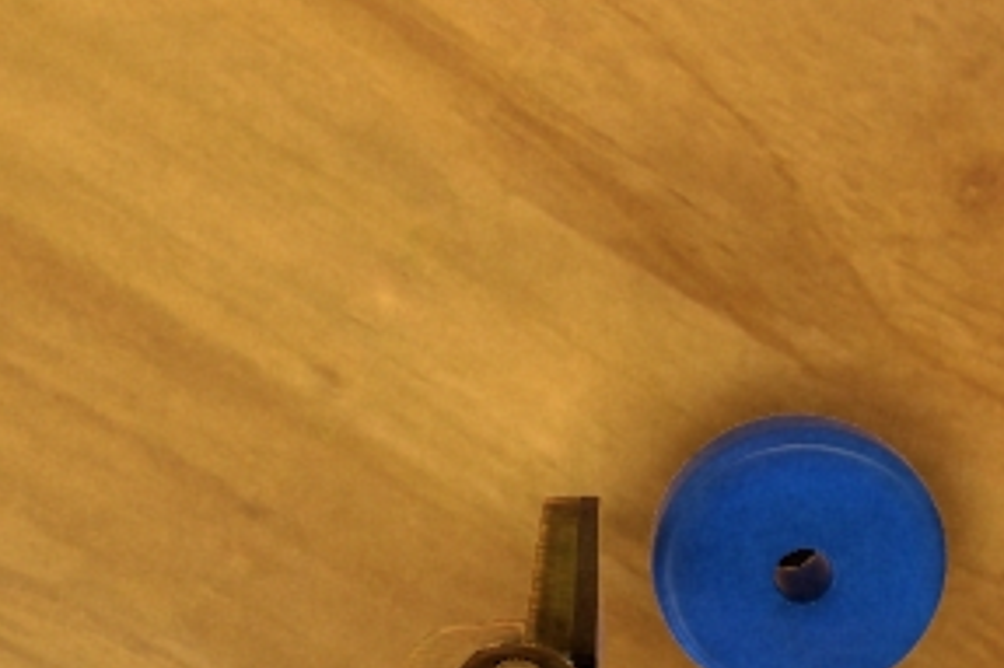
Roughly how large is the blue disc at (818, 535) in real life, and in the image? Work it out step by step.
Actual size ≈ 3.8 cm
Edges: (694, 660), (900, 454)
Apparent size = √((900 - 694)² + (660 - 454)²) = 291 px
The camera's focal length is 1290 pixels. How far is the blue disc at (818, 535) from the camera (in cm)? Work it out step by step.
Distance = focal length × actual size / apparent size = 1290 × 3.8 / 291 = 16.8 cm
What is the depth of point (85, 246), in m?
0.162
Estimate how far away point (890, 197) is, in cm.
16.4
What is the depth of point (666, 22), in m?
0.158
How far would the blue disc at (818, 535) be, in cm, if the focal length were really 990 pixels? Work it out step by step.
Distance = focal length × actual size / apparent size = 990 × 3.8 / 291 = 12.9 cm
